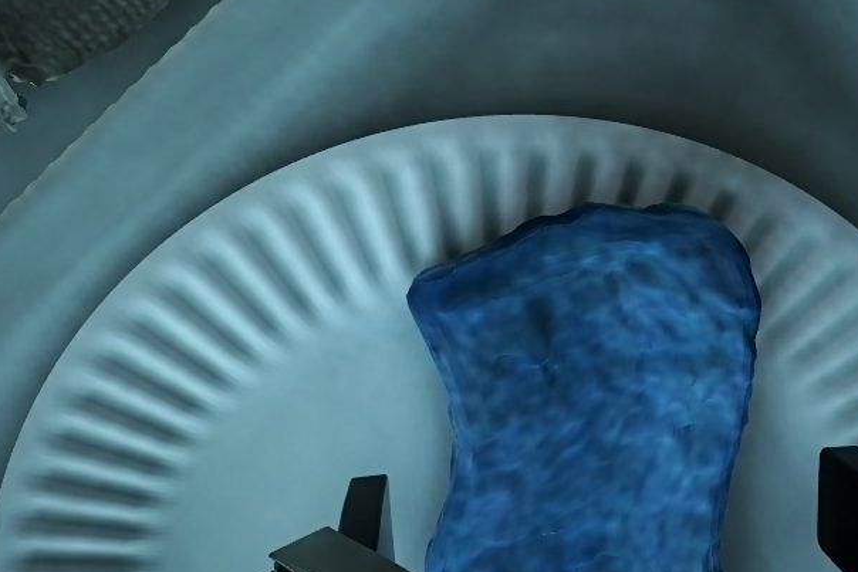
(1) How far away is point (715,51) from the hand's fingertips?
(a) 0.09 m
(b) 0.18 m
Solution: (a)
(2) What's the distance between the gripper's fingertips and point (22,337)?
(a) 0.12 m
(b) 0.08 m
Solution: (a)
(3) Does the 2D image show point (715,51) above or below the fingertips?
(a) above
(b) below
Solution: (a)
